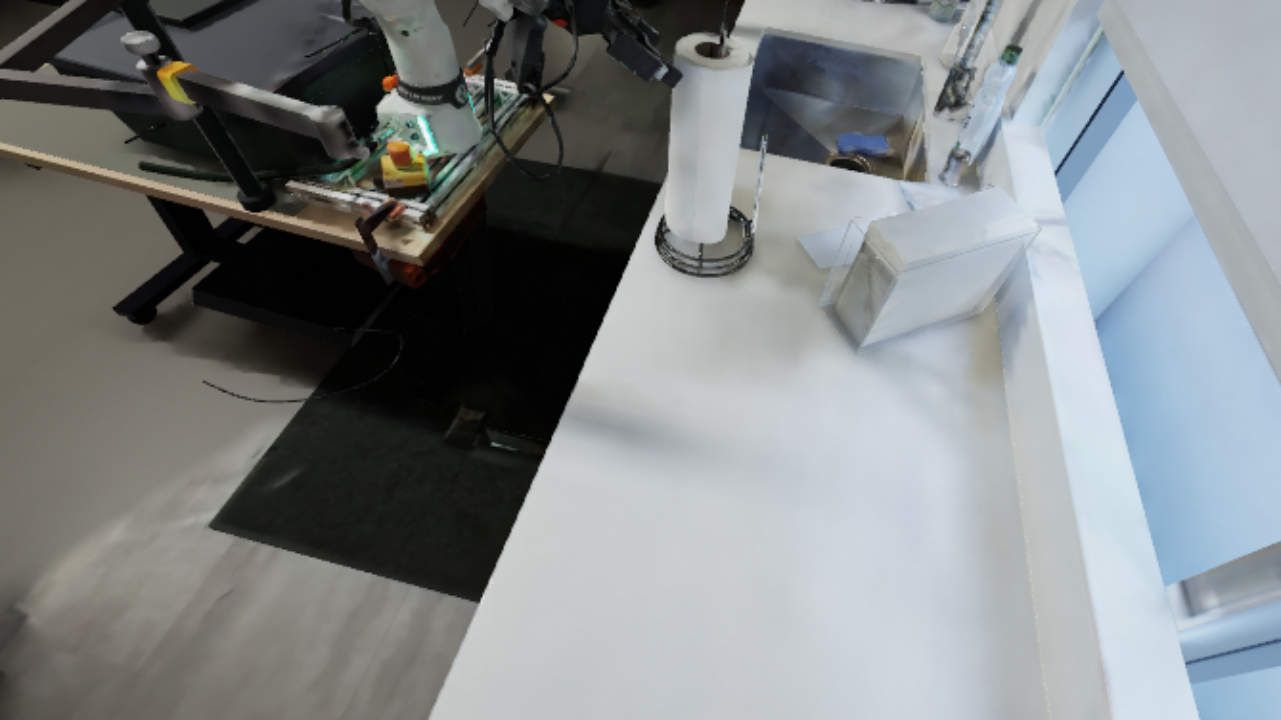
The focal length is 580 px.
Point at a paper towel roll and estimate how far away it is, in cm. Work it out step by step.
Pixel: (715, 152)
Edges: (713, 32), (728, 214)
Span in the image = sqrt((728 - 713)**2 + (214 - 32)**2) = 183 px
True span ~ 25.1 cm
Distance from the camera = focal length * true span / span in the image = 580 * 25.1 / 183 = 79.6 cm
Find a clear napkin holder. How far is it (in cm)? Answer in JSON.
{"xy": [910, 299], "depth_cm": 79.3}
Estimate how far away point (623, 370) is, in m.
0.806
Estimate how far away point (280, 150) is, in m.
1.099
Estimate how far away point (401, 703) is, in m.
1.263
